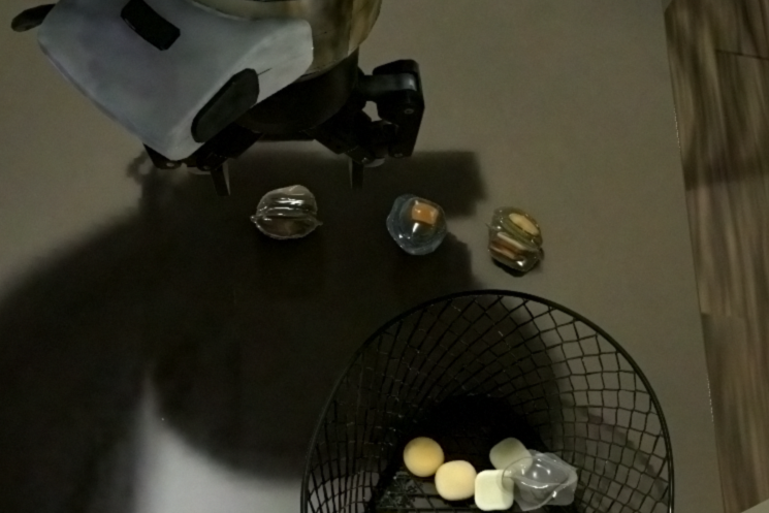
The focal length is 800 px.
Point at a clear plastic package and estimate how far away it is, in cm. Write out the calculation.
Pixel: (508, 245)
Endpoints: (514, 206), (514, 268)
Size in the image = 268 - 206 = 62 px
Physical size: about 4.2 cm
Distance from the camera = focal length * physical size / size in the image = 800 * 4.2 / 62 = 54.2 cm
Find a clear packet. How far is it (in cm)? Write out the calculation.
Pixel: (299, 221)
Endpoints: (256, 224), (315, 204)
Size in the image = sqrt((315 - 256)^2 + (224 - 204)^2) = 62 px
Physical size: about 4.0 cm
Distance from the camera = focal length * physical size / size in the image = 800 * 4.0 / 62 = 51.6 cm
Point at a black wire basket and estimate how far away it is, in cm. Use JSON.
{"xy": [487, 408], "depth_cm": 49.5}
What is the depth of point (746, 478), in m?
1.50
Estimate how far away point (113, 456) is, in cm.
44.7
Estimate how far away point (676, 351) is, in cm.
54.1
